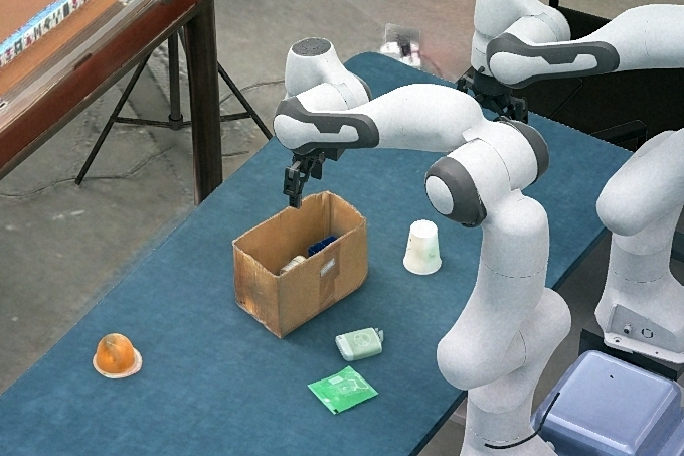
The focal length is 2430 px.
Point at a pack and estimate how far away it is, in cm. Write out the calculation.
Location: (350, 345)
Endpoints: (339, 350), (383, 338)
Size in pixels = √((383 - 339)² + (350 - 338)²) = 46 px
Actual size ≈ 8.9 cm
Depth = focal length · actual size / size in pixels = 2430 · 8.9 / 46 = 470.2 cm
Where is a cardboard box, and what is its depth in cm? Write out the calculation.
Location: (290, 288)
Endpoints: (236, 302), (366, 218)
Size in pixels = √((366 - 236)² + (302 - 218)²) = 155 px
Actual size ≈ 29.7 cm
Depth = focal length · actual size / size in pixels = 2430 · 29.7 / 155 = 465.6 cm
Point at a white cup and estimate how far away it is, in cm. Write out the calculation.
Location: (422, 264)
Endpoints: (422, 220), (422, 274)
Size in pixels = 274 - 220 = 54 px
Actual size ≈ 10.5 cm
Depth = focal length · actual size / size in pixels = 2430 · 10.5 / 54 = 472.5 cm
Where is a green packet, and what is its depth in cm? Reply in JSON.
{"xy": [351, 384], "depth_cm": 448.1}
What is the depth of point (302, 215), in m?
4.666
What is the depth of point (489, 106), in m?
4.507
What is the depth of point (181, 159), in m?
6.183
